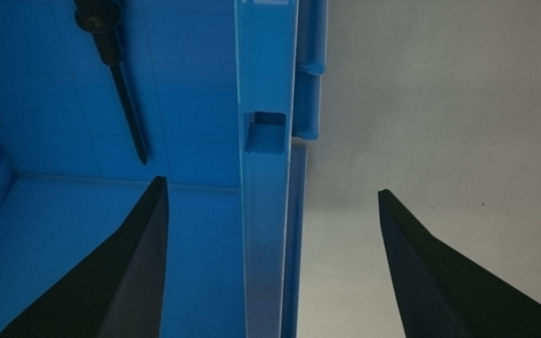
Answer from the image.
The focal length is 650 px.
From the look of it, the screwdriver near <92, 22> is 21.8cm from the camera.
In camera coordinates, pixel <339, 118> has a depth of 27.3cm.
The distance between the lens and pixel <203, 23> is 23.6cm.
The screwdriver near <92, 22> lies at a distance from pixel <62, 268> of about 11.8cm.
The real-world distance between pixel <203, 23> and pixel <339, 118> is approximately 7.3cm.
From the look of it, pixel <529, 283> is 36.1cm from the camera.
Weighing pixel <36, 270> against pixel <377, 17> for camera distance, the nearer is pixel <377, 17>.
The camera depth at pixel <62, 268> is 28.3cm.
